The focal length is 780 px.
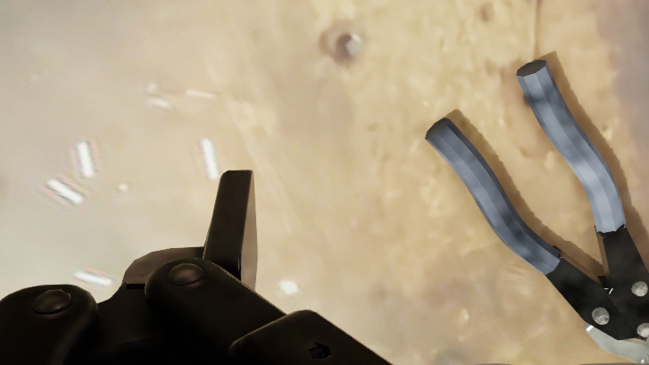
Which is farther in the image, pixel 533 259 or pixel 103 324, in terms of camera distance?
pixel 533 259

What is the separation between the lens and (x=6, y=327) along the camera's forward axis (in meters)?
0.103

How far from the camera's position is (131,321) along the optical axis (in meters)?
0.113

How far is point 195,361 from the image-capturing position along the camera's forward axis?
11.4 centimetres

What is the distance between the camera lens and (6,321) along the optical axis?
104mm

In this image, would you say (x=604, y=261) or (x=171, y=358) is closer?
(x=171, y=358)

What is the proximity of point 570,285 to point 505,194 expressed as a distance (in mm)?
72

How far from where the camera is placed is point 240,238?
0.128 metres

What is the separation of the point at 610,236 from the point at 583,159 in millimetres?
52

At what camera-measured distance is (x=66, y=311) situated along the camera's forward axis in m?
0.106

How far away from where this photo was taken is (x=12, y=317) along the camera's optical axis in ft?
0.345

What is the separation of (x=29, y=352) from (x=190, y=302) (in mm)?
21

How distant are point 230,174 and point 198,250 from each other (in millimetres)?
23

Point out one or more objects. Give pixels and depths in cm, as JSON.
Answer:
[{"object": "snips", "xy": [631, 305], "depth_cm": 46.4}]

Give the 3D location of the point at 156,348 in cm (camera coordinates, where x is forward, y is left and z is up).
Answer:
(11.0, 2.4, -2.3)

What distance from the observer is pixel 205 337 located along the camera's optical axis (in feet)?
0.331

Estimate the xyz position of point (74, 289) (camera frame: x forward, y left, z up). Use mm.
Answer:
(111, 36, -15)

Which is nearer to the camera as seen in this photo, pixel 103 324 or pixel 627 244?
pixel 103 324
